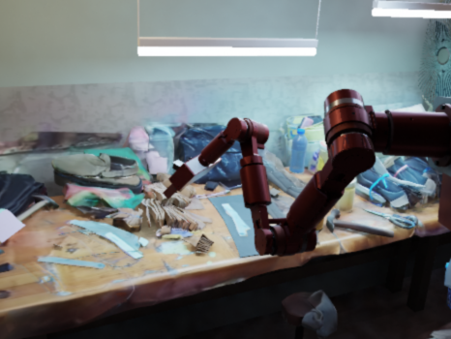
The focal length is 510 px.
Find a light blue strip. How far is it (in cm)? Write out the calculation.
Pixel: (46, 259)
Edge pixels: (39, 258), (104, 266)
Apparent span = √((104 - 39)² + (266 - 258)²) = 65 px
Real span ≈ 18.4 cm
Depth = focal length · real span / apparent span = 510 · 18.4 / 65 = 144.4 cm
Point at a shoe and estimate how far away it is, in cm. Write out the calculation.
Pixel: (77, 167)
Edge pixels: (52, 165), (138, 165)
Apparent span = 138 - 52 = 86 px
Real span ≈ 28.4 cm
Depth = focal length · real span / apparent span = 510 · 28.4 / 86 = 168.4 cm
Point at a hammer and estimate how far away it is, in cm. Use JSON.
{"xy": [369, 230], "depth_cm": 162.2}
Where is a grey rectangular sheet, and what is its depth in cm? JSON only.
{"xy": [246, 245], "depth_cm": 151.4}
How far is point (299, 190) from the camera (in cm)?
187.9
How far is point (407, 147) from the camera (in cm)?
100.1
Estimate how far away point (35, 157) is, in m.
1.796
